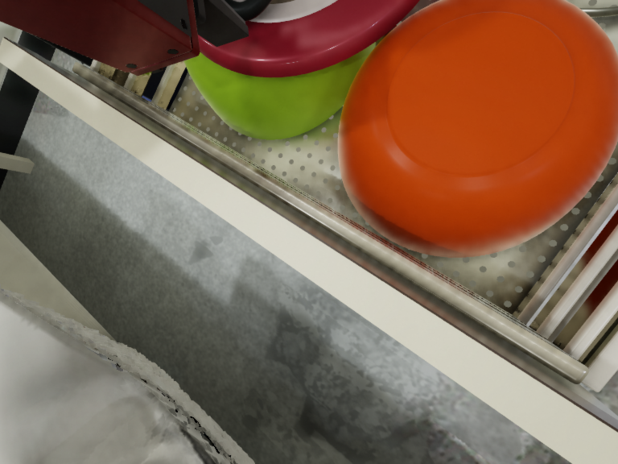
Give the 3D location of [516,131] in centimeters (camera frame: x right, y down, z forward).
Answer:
(12.7, -6.2, 19.6)

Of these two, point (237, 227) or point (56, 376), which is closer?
point (237, 227)

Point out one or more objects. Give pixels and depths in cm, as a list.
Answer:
- orange bowl [533, 128]: 19.4 cm

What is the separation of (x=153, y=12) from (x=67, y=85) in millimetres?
177

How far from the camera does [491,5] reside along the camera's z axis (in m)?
0.21

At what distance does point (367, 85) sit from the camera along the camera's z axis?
0.23m

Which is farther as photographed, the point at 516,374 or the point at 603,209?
the point at 603,209

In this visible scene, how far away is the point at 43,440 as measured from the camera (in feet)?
1.13

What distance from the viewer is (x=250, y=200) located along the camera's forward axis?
181 millimetres

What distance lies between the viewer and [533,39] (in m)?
0.20

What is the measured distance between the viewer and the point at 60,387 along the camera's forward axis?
377mm

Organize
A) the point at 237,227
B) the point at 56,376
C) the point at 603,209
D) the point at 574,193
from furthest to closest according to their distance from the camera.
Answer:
the point at 56,376, the point at 603,209, the point at 574,193, the point at 237,227

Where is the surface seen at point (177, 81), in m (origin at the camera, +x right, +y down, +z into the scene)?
(-0.174, -0.197, 0.393)

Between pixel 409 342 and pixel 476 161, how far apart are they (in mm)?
127

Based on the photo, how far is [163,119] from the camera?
0.830ft

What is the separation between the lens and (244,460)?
21.99 inches

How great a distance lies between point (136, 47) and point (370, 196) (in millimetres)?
183

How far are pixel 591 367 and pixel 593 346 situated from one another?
0.01 meters
